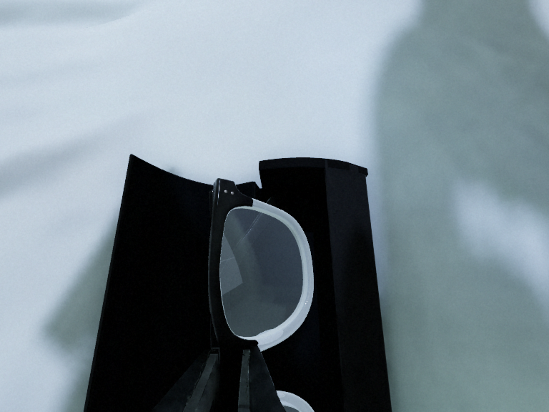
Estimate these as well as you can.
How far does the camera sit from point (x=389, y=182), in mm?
134 mm
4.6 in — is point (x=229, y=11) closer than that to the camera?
no
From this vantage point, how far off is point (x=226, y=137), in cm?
13.7 cm
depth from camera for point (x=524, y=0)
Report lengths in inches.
6.8 in
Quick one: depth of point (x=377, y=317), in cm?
9.4 cm
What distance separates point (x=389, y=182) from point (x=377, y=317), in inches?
2.8 in
